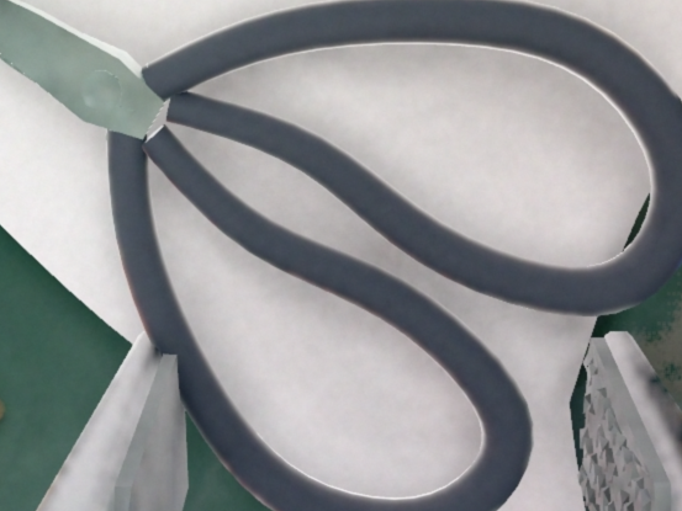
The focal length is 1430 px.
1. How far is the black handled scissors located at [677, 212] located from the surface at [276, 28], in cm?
approximately 6.0 cm
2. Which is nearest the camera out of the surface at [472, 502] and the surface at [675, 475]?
the surface at [675, 475]
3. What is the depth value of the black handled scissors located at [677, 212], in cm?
approximately 19.7 cm
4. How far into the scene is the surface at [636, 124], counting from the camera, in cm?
approximately 19.5 cm
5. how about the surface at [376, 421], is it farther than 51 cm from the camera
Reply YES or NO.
NO
